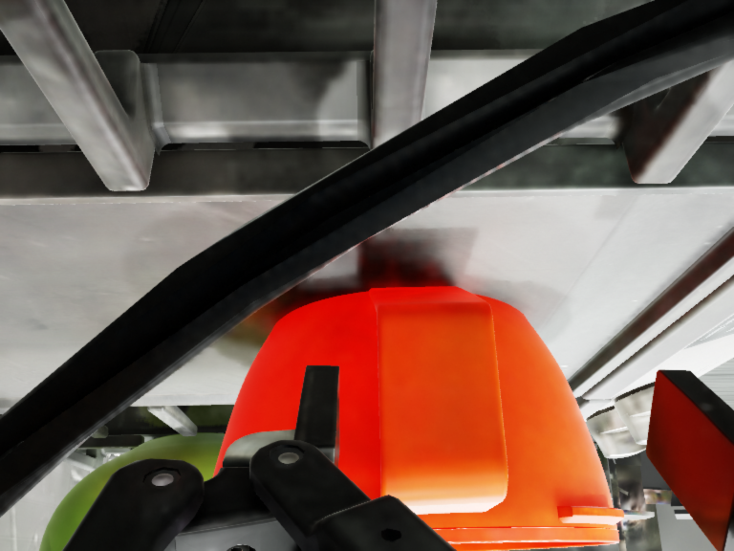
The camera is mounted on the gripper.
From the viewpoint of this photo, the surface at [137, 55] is 6 inches away.
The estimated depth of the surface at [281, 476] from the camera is 4 inches.
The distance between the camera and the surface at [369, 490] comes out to 8 inches.
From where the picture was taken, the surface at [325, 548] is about 4 inches away.
